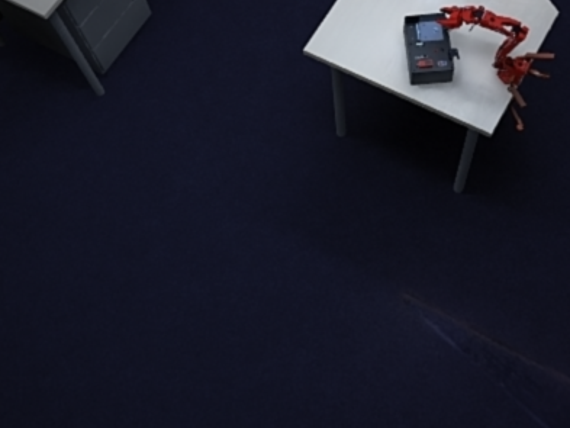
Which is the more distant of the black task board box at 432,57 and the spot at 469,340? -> The spot at 469,340, I'd say.
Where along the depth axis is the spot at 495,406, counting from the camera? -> 290 cm from the camera.
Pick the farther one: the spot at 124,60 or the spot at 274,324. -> The spot at 124,60, by depth.
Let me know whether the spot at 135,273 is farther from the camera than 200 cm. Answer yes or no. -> Yes
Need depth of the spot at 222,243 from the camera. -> I'd estimate 330 cm.
